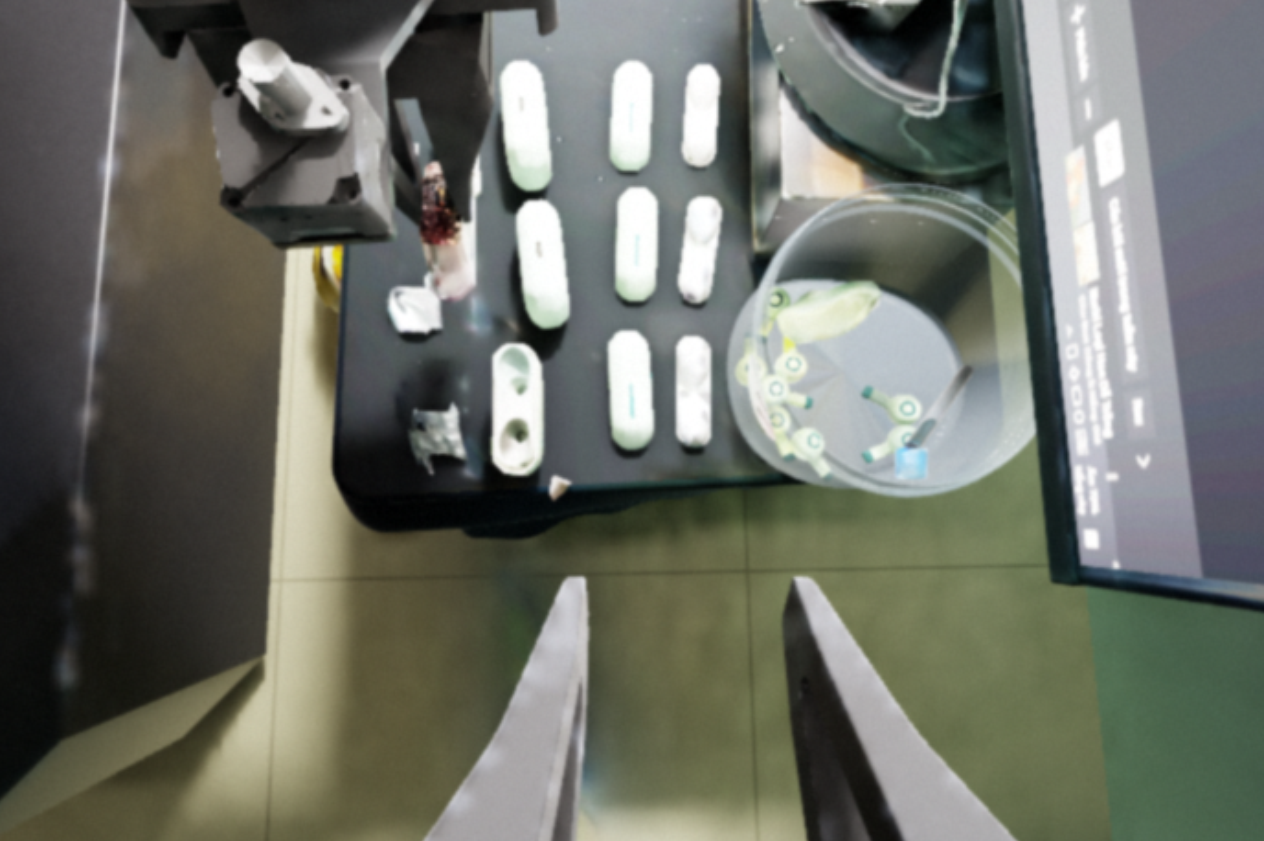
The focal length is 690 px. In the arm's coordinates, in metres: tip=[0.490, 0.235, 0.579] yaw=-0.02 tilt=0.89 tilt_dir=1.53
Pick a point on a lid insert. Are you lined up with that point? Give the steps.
Lid insert: at (689, 384)
Spot straight below the gripper: (629, 524)
Error right in the picture ≈ 0.024 m
Error up in the picture ≈ 0.077 m
Picture right, in the arm's axes = (cos(yaw), sin(yaw)) = (cos(-0.02), sin(-0.02)) = (1.000, -0.020)
Picture up, in the arm's axes = (-sin(yaw), cos(yaw)) = (0.020, 1.000)
Move = error right × picture right + error up × picture up = 0.024 × (1.000, -0.020) + 0.077 × (0.020, 1.000) = (0.026, 0.077) m
Target = tip + move = (0.490, 0.235) + (0.026, 0.077) = (0.516, 0.312) m
Length of the move = √(0.026² + 0.077²) = 0.081 m
Lined up (within 0.02 m)? 0.081 ≥ 0.02, so no
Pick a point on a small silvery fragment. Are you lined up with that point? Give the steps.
Small silvery fragment: at (427, 314)
Spot straight below the gripper: (629, 524)
Error right in the picture ≈ -0.107 m
Error up in the picture ≈ 0.110 m
Picture right, in the arm's axes = (cos(yaw), sin(yaw)) = (cos(-0.02), sin(-0.02)) = (1.000, -0.020)
Picture up, in the arm's axes = (-sin(yaw), cos(yaw)) = (0.020, 1.000)
Move = error right × picture right + error up × picture up = -0.107 × (1.000, -0.020) + 0.110 × (0.020, 1.000) = (-0.105, 0.112) m
Target = tip + move = (0.490, 0.235) + (-0.105, 0.112) = (0.385, 0.347) m
Length of the move = √((-0.105)² + 0.112²) = 0.154 m
Lined up (within 0.02 m)? 0.154 ≥ 0.02, so no
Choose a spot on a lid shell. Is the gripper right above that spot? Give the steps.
Lid shell: at (634, 100)
Spot straight below the gripper: (629, 524)
Error right in the picture ≈ -0.003 m
Error up in the picture ≈ 0.222 m
Picture right, in the arm's axes = (cos(yaw), sin(yaw)) = (cos(-0.02), sin(-0.02)) = (1.000, -0.020)
Picture up, in the arm's axes = (-sin(yaw), cos(yaw)) = (0.020, 1.000)
Move = error right × picture right + error up × picture up = -0.003 × (1.000, -0.020) + 0.222 × (0.020, 1.000) = (0.001, 0.222) m
Target = tip + move = (0.490, 0.235) + (0.001, 0.222) = (0.491, 0.457) m
Length of the move = √(0.001² + 0.222²) = 0.222 m
Lined up (within 0.02 m)? 0.222 ≥ 0.02, so no
